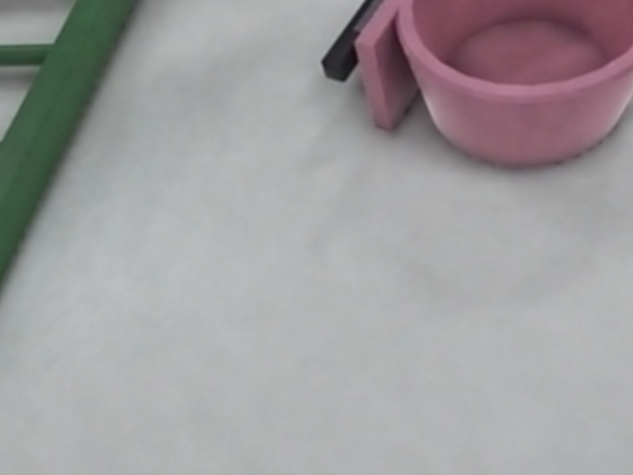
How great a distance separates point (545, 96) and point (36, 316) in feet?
0.316

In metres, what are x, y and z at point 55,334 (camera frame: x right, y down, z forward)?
(-0.047, 0.017, 0.116)

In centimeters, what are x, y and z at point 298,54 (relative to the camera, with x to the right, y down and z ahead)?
(-0.4, -4.0, 13.8)

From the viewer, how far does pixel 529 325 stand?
0.312 ft

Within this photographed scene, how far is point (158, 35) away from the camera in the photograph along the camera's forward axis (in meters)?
0.153

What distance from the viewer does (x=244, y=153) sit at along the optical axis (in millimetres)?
127

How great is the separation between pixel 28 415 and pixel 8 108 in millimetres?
78

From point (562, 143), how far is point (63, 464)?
9.6cm

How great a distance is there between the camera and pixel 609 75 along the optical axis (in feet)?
0.288

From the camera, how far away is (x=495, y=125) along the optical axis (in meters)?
0.098

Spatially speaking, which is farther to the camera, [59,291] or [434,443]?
[59,291]

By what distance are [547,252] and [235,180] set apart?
6.0cm

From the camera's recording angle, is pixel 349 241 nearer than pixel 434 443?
No

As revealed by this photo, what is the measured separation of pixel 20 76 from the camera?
15.7 cm

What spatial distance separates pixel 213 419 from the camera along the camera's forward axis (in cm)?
10.0

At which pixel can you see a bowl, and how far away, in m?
(546,31), 0.119 m

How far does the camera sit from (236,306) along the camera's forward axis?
11.0 cm
